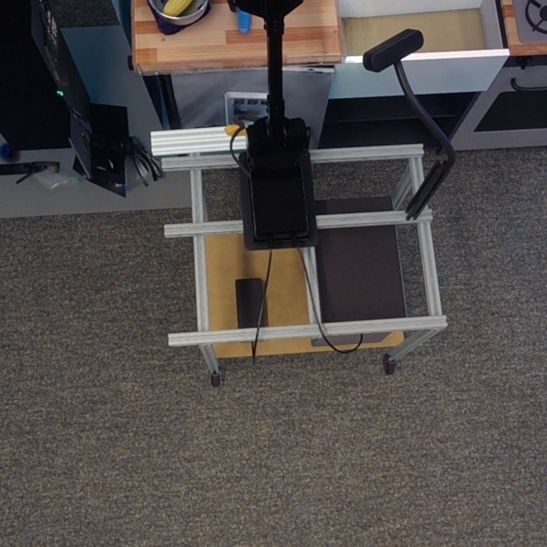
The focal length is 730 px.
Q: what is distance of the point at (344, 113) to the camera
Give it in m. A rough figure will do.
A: The depth is 1.7 m.
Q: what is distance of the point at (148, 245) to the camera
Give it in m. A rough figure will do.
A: The depth is 1.8 m.
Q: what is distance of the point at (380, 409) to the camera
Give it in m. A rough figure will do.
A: The depth is 1.7 m.
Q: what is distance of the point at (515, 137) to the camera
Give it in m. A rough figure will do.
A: The depth is 1.8 m.
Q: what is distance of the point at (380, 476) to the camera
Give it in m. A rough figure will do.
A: The depth is 1.7 m.
